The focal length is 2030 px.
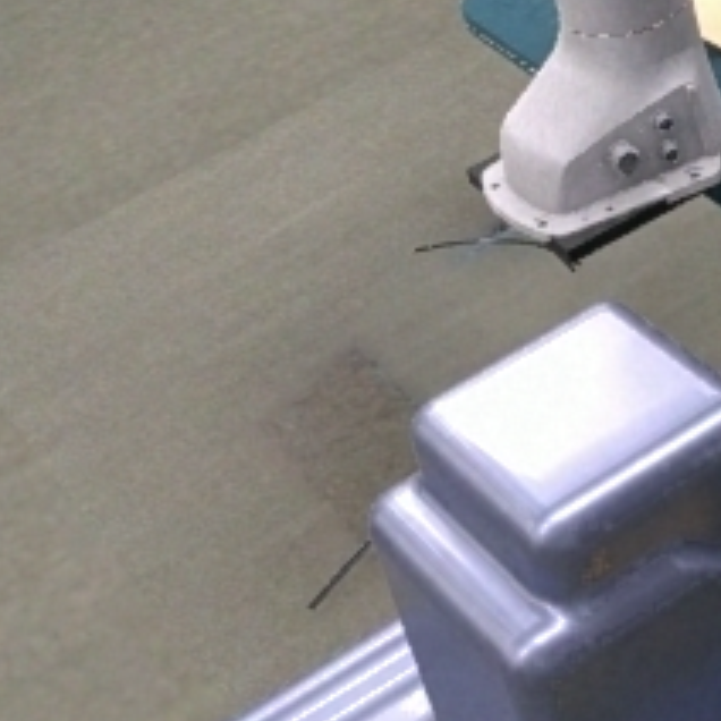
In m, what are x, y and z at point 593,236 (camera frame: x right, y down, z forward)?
(0.191, -0.101, 1.651)

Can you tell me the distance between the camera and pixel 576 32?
1643 mm

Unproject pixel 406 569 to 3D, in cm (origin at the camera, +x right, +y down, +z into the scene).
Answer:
(3.5, 15.9, 154.0)

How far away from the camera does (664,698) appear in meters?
1.493

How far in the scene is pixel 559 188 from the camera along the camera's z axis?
5.449 feet

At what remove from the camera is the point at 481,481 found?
4.794ft

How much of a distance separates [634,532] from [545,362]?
17.0 cm

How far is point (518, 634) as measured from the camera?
1.430m

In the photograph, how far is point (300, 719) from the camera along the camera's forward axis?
182.8 centimetres

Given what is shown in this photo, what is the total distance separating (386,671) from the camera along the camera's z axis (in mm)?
1849

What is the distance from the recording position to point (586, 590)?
4.683 feet

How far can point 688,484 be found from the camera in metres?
1.431

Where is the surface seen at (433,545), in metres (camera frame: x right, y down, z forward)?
(0.055, 0.139, 1.522)
